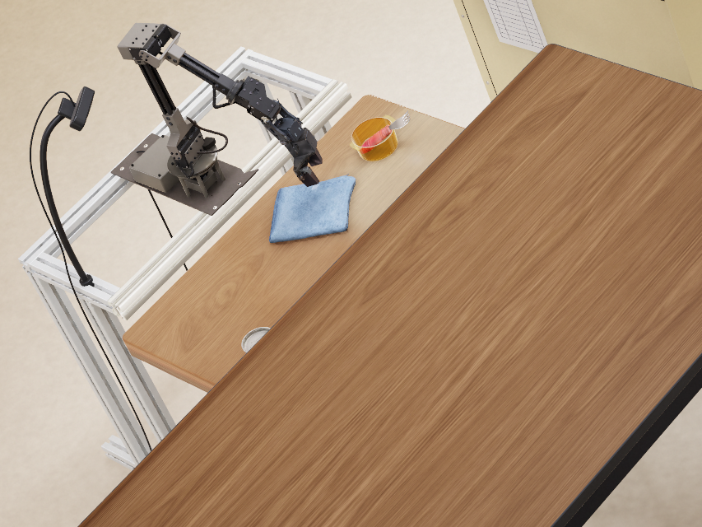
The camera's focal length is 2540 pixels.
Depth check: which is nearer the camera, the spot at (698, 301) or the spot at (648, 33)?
the spot at (698, 301)
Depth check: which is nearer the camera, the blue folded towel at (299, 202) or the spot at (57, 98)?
the blue folded towel at (299, 202)
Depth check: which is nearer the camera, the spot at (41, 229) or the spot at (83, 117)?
the spot at (83, 117)
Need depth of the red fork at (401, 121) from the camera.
4.82 meters
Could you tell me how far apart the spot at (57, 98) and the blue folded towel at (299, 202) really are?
1.78 meters
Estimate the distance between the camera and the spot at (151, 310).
4.73 meters
